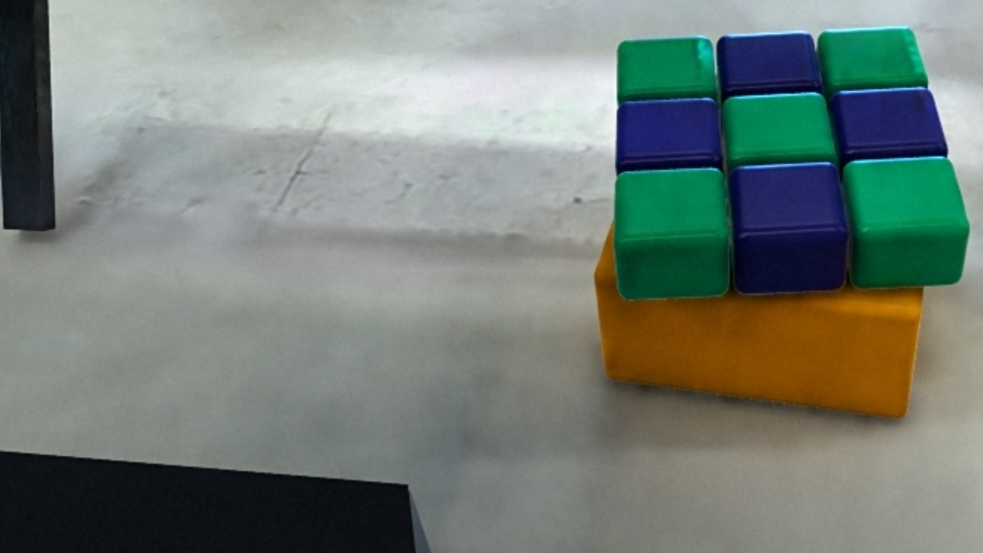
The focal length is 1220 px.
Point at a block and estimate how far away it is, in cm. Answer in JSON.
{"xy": [743, 212], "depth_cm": 62.7}
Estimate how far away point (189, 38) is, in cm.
102.1
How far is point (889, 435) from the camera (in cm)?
68.8
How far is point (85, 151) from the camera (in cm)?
91.3
